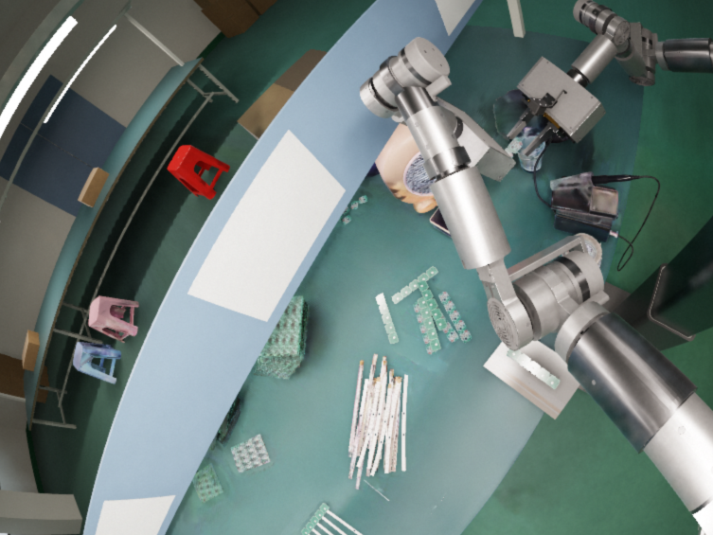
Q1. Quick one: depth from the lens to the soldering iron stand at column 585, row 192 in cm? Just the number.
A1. 60.7

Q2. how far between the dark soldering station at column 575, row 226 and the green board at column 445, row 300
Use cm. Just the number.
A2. 38.2

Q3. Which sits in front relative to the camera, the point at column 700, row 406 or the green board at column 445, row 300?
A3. point at column 700, row 406

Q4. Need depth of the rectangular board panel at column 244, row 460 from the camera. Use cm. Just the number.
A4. 92.0

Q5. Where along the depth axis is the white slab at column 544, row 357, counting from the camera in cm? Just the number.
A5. 66.5

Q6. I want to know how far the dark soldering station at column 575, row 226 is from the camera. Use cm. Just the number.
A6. 68.9

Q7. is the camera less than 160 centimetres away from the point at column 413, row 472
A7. yes

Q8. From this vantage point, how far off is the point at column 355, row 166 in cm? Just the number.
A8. 63.4

